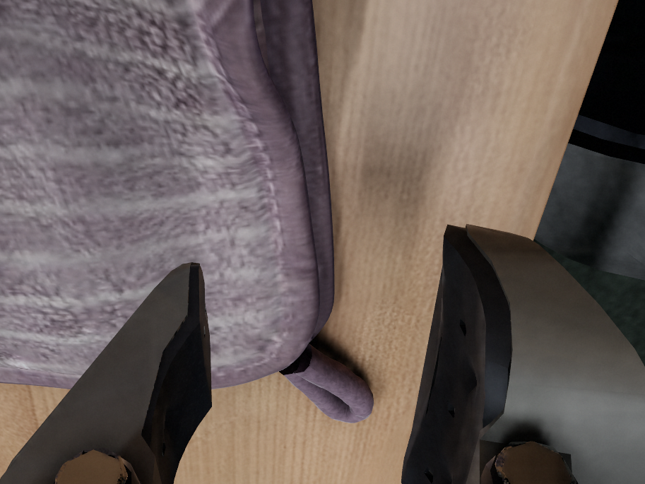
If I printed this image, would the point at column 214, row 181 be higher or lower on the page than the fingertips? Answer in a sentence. In the image, the point at column 214, row 181 appears higher than the fingertips.
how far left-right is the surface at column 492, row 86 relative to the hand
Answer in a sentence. To be in line with the surface at column 492, row 86, the fingertips should slide 33 mm to the right.
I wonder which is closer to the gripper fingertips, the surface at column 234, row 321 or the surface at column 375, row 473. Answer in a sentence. Checking the surface at column 234, row 321 against the surface at column 375, row 473, the one nearer my gripper is the surface at column 234, row 321.
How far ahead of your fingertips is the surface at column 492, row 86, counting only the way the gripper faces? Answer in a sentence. For the fingertips to be even with the surface at column 492, row 86, the arm must advance 32 mm.
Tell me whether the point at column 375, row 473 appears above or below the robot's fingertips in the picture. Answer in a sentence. In the picture, the point at column 375, row 473 is below the robot's fingertips.
